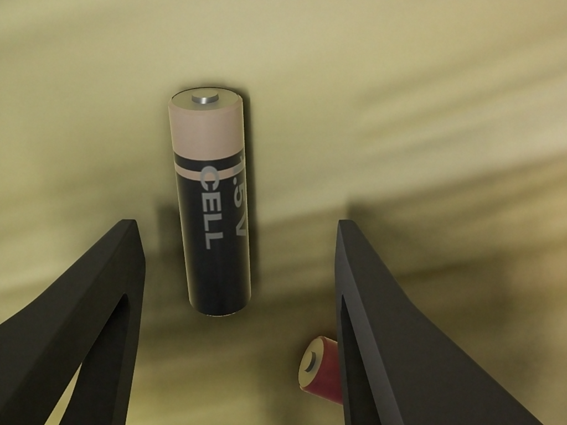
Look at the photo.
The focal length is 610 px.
**Question:** What distance is the spot at column 538, row 111 from the camera at in cm? Reply in plain English.
**Answer:** 12.8 centimeters, roughly.

**Question:** Give me the range from the camera to the spot at column 449, row 117. I need it in cm. Reply in plain English.
**Answer:** Close to 12.8 centimeters.

**Question:** The spot at column 49, row 400 closer than the spot at column 178, row 144? Answer yes or no.
**Answer:** yes

**Question:** Could you estimate how far the spot at column 334, row 86 is from the camera in cm? Reply in plain English.
**Answer:** Estimated at 12.4 centimeters.

**Question:** The spot at column 70, row 122 — depth in cm? Reply in plain English.
**Answer:** I'd estimate 12.8 centimeters.

**Question:** Can you tell if the spot at column 505, row 74 is more than 20 centimeters away from the camera? Answer yes or no.
**Answer:** no

**Question:** Estimate the true distance between the spot at column 505, row 74 and the spot at column 49, row 400. I need it in cm. Reply in plain English.
**Answer:** 10.2 centimeters or so.

